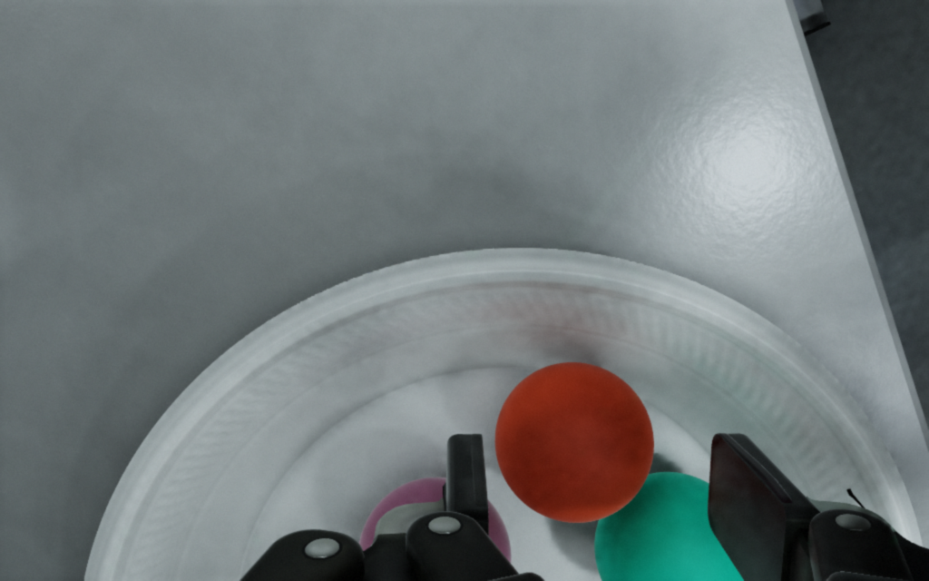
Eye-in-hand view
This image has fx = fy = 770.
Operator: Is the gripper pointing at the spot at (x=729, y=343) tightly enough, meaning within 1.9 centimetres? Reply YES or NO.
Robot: NO
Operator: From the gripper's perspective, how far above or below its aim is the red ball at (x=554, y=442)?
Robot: up: 0.3 centimetres
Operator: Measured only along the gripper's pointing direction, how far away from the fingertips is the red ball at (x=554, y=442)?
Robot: around 0.9 centimetres
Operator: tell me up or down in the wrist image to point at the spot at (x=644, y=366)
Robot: up
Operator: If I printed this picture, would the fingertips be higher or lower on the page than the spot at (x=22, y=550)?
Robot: higher
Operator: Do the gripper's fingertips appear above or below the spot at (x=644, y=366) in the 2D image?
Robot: below
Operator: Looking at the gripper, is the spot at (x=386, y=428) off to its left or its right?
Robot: left
